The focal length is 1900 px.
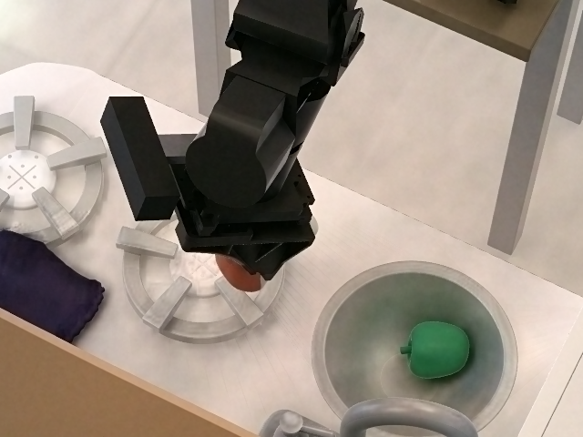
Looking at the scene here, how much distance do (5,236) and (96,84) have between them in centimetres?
17.0

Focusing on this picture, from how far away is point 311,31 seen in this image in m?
1.205

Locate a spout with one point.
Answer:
[451, 421]

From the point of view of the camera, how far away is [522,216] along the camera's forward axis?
2030 mm

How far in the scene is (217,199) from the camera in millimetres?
1231

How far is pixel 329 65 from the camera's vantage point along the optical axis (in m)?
1.230

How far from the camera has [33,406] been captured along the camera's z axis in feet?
4.169

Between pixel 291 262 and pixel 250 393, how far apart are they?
11.9 cm

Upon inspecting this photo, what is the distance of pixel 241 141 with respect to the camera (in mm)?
1193

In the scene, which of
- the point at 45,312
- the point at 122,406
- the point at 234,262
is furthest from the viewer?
the point at 45,312

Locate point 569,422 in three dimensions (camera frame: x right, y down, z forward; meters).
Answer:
(0.157, 0.116, 1.072)

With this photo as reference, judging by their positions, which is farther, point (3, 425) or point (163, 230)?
point (163, 230)

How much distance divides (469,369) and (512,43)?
0.265 meters

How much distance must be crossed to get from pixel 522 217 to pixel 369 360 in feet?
1.734

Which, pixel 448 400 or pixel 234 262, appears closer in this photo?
pixel 234 262

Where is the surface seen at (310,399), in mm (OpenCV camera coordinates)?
(15, 141, 1479)

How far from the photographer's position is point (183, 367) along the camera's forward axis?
1.491 m

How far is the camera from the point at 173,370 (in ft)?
4.887
